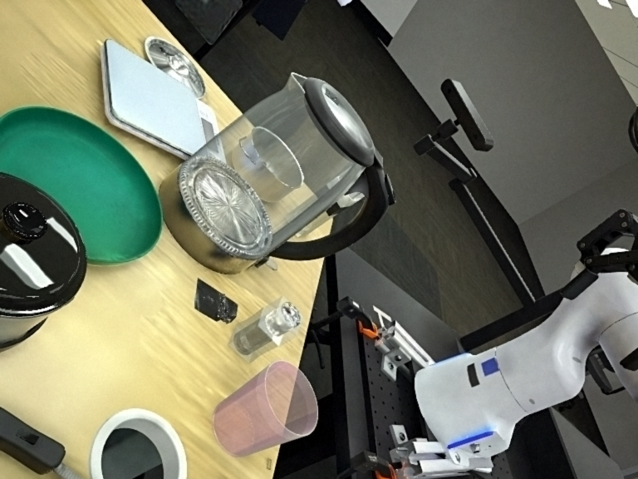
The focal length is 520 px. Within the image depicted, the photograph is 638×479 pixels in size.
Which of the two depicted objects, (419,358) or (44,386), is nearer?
(44,386)

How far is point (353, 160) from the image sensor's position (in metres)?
0.561

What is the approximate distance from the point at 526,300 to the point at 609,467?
583 mm

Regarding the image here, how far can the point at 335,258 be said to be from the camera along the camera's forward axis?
0.997 meters

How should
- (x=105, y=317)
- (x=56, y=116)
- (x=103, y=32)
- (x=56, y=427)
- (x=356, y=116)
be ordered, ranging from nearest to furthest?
(x=56, y=427)
(x=105, y=317)
(x=56, y=116)
(x=356, y=116)
(x=103, y=32)

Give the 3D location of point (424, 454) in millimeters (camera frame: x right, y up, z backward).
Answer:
(160, -325, -784)

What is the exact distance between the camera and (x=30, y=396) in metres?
0.392

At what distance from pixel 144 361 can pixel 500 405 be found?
21.43 inches

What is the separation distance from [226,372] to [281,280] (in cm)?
21.1

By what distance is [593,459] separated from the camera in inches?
51.32

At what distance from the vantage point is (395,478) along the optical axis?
2.417 feet

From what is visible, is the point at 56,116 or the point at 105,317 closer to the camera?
the point at 105,317

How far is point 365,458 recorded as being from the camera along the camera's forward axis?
66.9 centimetres

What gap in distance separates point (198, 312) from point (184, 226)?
102mm

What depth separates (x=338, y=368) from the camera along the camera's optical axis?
830 mm

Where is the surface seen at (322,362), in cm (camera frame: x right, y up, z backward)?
(0.6, -20.5, -86.4)

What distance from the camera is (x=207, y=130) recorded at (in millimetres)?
782
